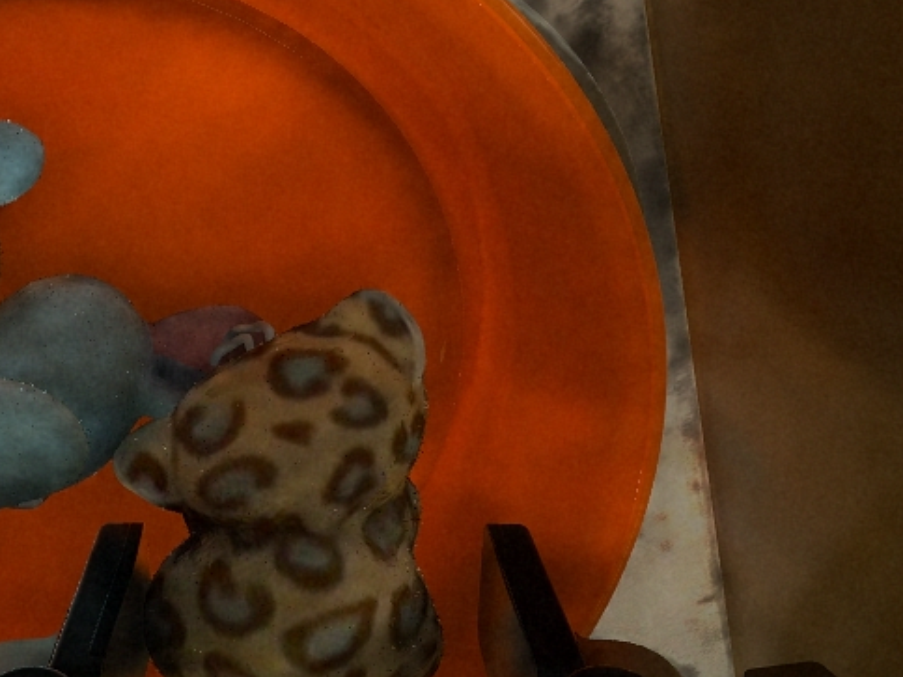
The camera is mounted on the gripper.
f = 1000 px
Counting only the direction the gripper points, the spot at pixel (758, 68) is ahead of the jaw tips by three centimetres.
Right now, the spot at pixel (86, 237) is six centimetres from the gripper tips.
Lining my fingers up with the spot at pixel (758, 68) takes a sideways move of seven centimetres right.
